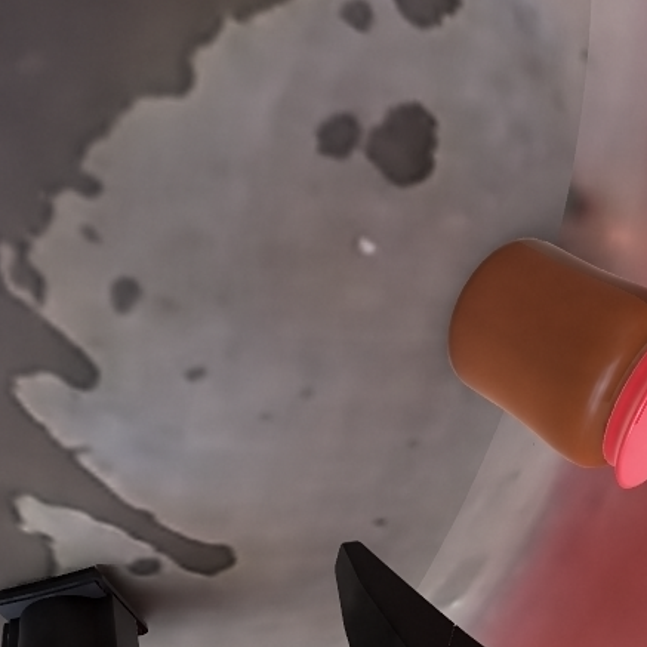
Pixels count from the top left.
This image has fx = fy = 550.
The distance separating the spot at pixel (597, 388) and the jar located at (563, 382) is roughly 0.6 inches.
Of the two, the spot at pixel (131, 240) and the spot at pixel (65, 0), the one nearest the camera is the spot at pixel (65, 0).
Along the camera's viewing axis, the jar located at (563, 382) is 8.2 inches out.
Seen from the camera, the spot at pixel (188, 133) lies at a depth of 7.3 inches.
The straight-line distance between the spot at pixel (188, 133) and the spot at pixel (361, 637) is 6.6 inches.
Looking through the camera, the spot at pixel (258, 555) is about 11.5 inches away.
